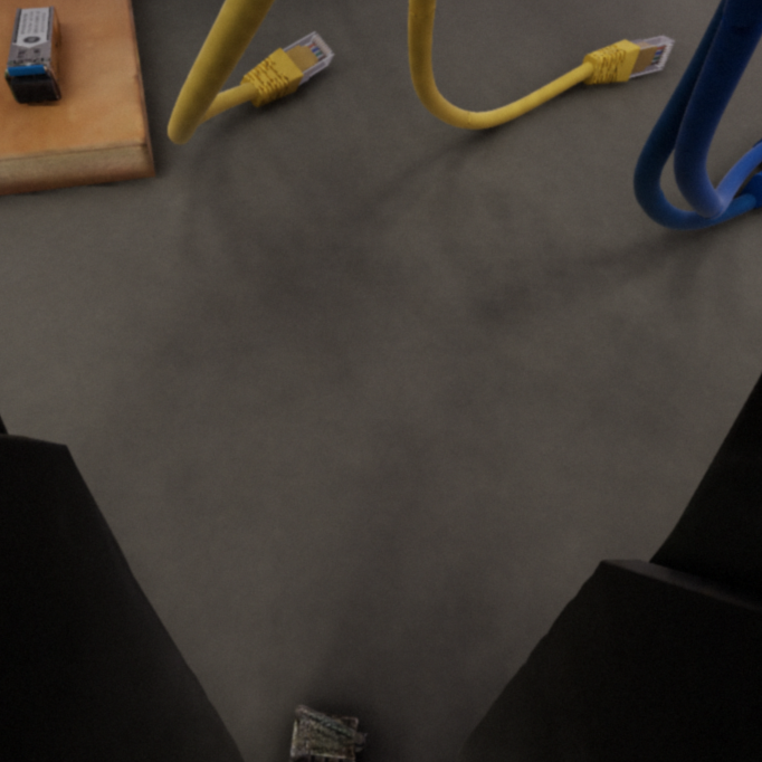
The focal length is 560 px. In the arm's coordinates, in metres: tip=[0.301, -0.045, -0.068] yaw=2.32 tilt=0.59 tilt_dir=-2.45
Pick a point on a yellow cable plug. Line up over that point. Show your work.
Yellow cable plug: pixel (287, 68)
Spot straight below the gripper: (349, 749)
Error right in the picture: about -0.024 m
Error up in the picture: about 0.224 m
Picture right, in the arm's axes = (cos(yaw), sin(yaw)) = (cos(2.32), sin(2.32)) = (-0.681, 0.732)
Picture up, in the arm's axes = (-sin(yaw), cos(yaw)) = (-0.732, -0.681)
Move = error right * picture right + error up * picture up = -0.024 * (-0.681, 0.732) + 0.224 * (-0.732, -0.681) = (-0.148, -0.170) m
New position = tip + move = (0.301, -0.045) + (-0.148, -0.170) = (0.153, -0.215) m
Distance to move = sqrt((-0.148)^2 + (-0.170)^2) = 0.225 m
Already lined up (within 0.02 m)? 0.225 >= 0.02, so no
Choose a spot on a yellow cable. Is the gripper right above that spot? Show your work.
Yellow cable: pixel (419, 21)
Spot straight below the gripper: (349, 749)
Error right in the picture: about 0.013 m
Error up in the picture: about 0.129 m
Picture right, in the arm's axes = (cos(yaw), sin(yaw)) = (cos(2.32), sin(2.32)) = (-0.681, 0.732)
Picture up, in the arm's axes = (-sin(yaw), cos(yaw)) = (-0.732, -0.681)
Move = error right * picture right + error up * picture up = 0.013 * (-0.681, 0.732) + 0.129 * (-0.732, -0.681) = (-0.103, -0.078) m
New position = tip + move = (0.301, -0.045) + (-0.103, -0.078) = (0.198, -0.123) m
Distance to move = sqrt((-0.103)^2 + (-0.078)^2) = 0.129 m
Lined up (within 0.02 m)? 0.129 >= 0.02, so no
